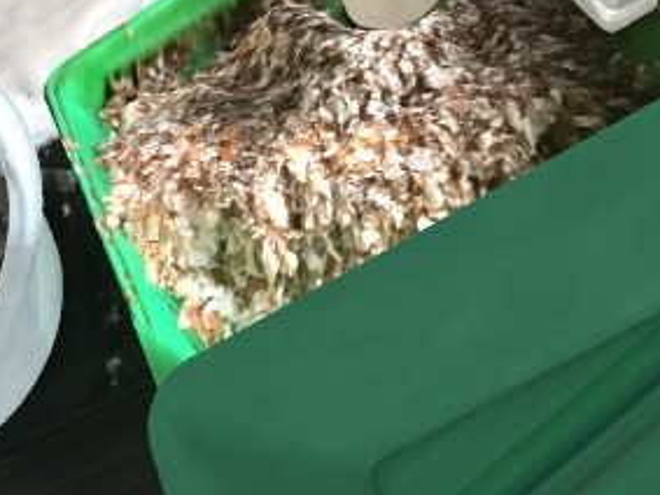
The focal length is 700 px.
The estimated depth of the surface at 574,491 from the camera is 18.1 in.
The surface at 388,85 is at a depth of 22.0 in.
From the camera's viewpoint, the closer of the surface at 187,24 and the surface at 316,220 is the surface at 316,220.
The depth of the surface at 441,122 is 21.1 in.
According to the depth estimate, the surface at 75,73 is 25.8 in from the camera.
